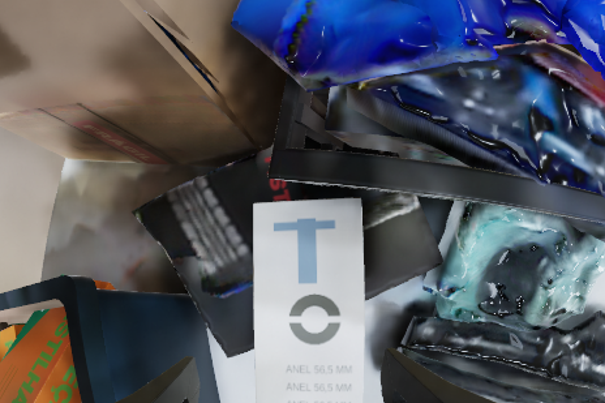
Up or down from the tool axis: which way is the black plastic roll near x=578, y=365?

Down.

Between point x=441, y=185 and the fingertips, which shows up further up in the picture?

Point x=441, y=185.

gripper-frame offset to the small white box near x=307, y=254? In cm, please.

0.8 centimeters right; 1.9 centimeters up; 5.2 centimeters forward.

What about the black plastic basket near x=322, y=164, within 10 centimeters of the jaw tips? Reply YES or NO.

YES.

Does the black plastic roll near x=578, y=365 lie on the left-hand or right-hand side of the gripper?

Right.

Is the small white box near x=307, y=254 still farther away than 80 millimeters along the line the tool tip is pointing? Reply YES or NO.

NO.

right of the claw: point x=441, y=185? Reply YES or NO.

YES.

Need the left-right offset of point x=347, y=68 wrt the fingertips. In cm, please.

1.7 centimeters right.

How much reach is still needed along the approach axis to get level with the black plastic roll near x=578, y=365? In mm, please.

Roughly 31 millimeters.

